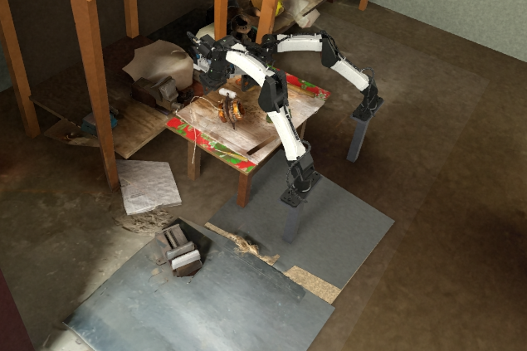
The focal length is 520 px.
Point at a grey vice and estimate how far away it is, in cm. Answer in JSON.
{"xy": [187, 256], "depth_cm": 190.1}
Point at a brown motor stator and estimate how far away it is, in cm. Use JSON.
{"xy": [226, 111], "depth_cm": 205.9}
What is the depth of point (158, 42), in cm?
264.4
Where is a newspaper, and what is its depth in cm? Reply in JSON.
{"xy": [138, 182], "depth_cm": 226.9}
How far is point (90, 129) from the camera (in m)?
2.12
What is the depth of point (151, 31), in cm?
287.2
